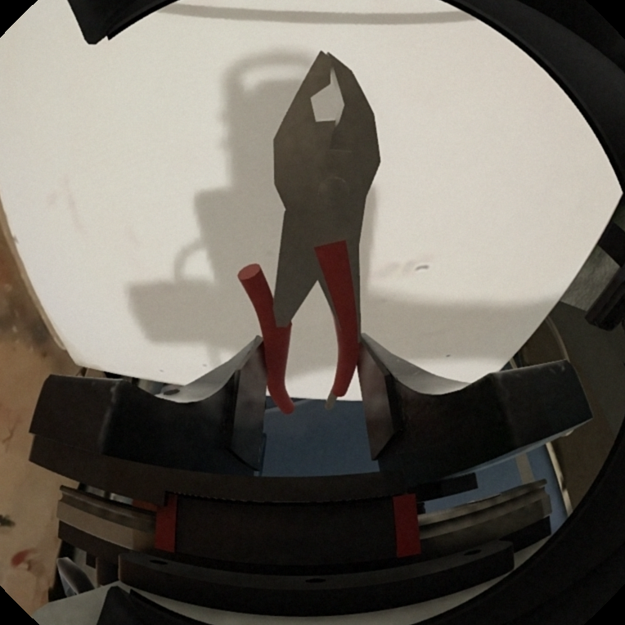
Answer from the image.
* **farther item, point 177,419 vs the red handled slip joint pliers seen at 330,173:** red handled slip joint pliers seen at 330,173
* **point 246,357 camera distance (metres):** 0.110
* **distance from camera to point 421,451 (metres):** 0.064
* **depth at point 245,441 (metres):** 0.095
